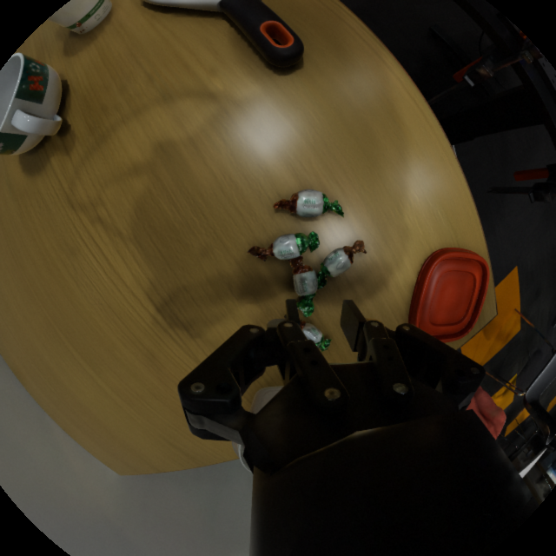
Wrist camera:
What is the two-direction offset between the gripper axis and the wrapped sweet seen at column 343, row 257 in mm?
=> For a straight-on approach to the wrapped sweet seen at column 343, row 257, shift the end effector 27 mm to the right and 32 mm up.
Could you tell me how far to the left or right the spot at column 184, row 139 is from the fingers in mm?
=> To be in line with the spot at column 184, row 139, the fingertips should slide 113 mm to the left.
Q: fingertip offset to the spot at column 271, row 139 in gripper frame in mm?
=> To bring the fingertips to the spot at column 271, row 139, the gripper must move 35 mm to the left, 133 mm up and 52 mm forward.
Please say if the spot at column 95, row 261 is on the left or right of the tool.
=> To center on the spot at column 95, row 261, the arm must translate left.
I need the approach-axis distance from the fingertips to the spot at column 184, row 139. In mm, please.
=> The approach-axis offset between the TCP and the spot at column 184, row 139 is 52 mm.
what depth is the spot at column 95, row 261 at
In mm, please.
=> The spot at column 95, row 261 sits 211 mm from the camera.
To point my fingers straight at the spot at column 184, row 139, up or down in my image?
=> Pointing the TCP at the spot at column 184, row 139 means moving it in the image up.
